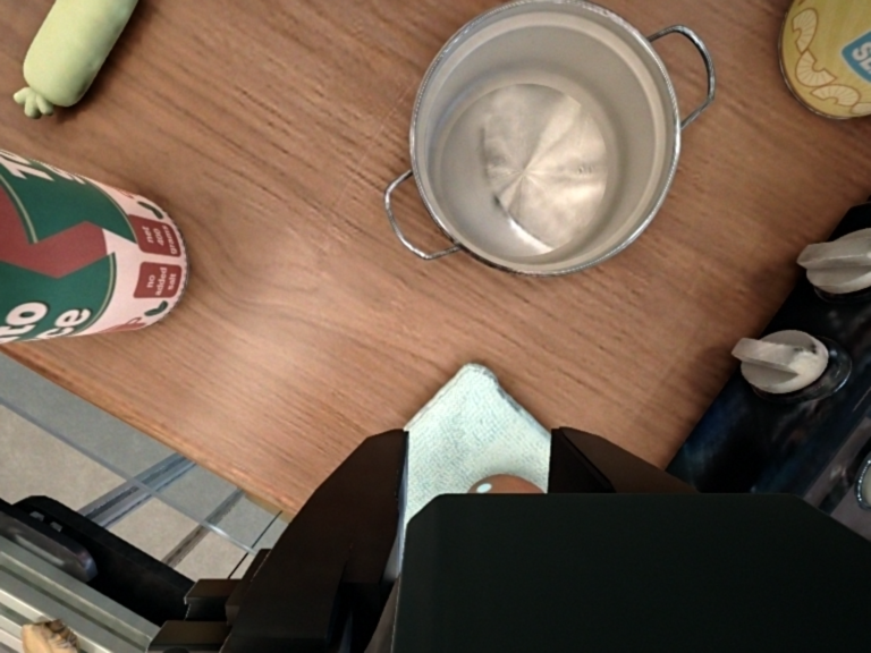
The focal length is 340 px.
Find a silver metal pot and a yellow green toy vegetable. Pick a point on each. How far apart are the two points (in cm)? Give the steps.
Silver metal pot: at (500, 146), depth: about 15.4 cm
Yellow green toy vegetable: at (77, 33), depth: about 14.0 cm
Gap across the image: about 18.4 cm
Depth gap = 15.4 - 14.0 = 1.4 cm
Total distance = sqrt(gap across the image^2 + depth gap^2) = sqrt(18.4^2 + 1.4^2) = 18.5 cm
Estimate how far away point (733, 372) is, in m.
0.16
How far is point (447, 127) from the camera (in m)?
0.15
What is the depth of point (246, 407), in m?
0.17
